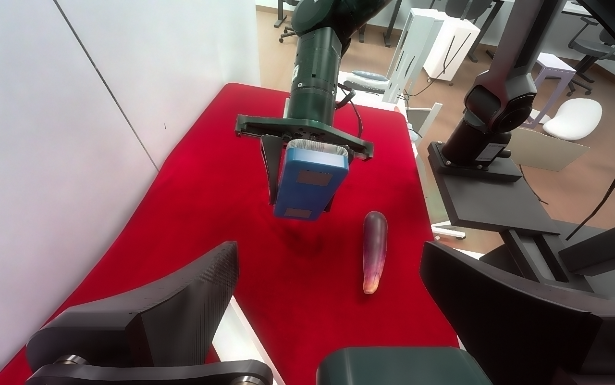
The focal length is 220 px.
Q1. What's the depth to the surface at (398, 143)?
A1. I'd say 641 mm.

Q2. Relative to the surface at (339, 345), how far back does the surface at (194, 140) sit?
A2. 238 mm.

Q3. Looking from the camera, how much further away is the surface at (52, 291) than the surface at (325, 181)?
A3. 128 mm more distance.

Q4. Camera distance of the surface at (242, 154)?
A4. The camera is 547 mm from the surface at (242, 154).

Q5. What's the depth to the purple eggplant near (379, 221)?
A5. Around 413 mm.

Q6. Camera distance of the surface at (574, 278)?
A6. Looks like 378 mm.

